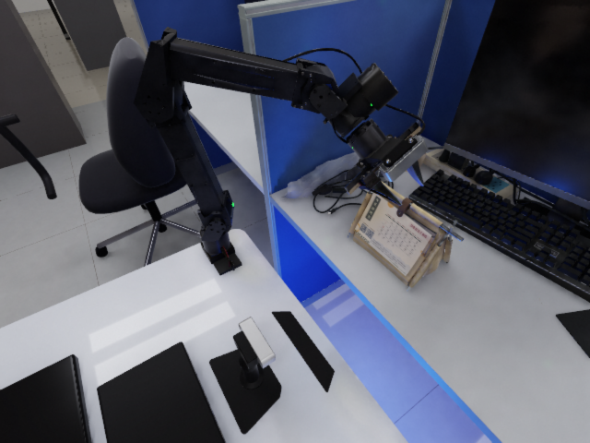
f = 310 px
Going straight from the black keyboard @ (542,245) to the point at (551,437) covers 38.2 cm.
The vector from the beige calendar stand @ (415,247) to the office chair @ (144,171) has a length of 100.9 cm.
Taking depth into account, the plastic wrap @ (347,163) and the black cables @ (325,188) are 12.3 cm apart.
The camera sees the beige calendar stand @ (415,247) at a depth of 63.8 cm.
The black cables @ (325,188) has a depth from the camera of 88.8 cm.
